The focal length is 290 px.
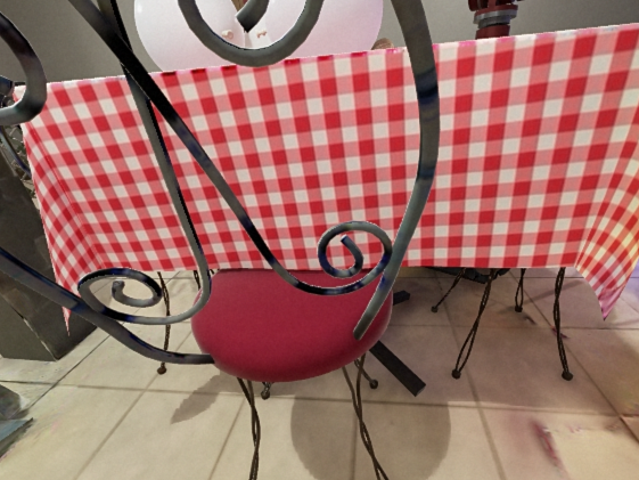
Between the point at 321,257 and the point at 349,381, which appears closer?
the point at 321,257

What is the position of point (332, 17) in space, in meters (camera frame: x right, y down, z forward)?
(0.025, -0.363, 0.540)

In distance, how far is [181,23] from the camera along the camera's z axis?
2.062 feet

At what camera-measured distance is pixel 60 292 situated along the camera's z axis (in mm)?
230

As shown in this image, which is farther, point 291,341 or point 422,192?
point 291,341

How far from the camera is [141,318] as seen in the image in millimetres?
265

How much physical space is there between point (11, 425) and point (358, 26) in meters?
1.22

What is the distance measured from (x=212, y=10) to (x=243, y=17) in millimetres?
620

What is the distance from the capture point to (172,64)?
0.68 meters

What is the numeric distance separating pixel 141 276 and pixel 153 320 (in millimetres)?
60

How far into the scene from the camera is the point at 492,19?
0.95 meters

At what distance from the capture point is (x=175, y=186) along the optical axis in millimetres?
192

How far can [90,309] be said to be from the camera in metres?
0.24

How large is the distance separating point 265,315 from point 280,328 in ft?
0.11

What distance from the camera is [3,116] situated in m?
0.16

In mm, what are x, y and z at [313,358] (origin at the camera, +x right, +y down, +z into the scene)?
(-5, 135, 311)

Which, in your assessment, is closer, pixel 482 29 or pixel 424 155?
pixel 424 155
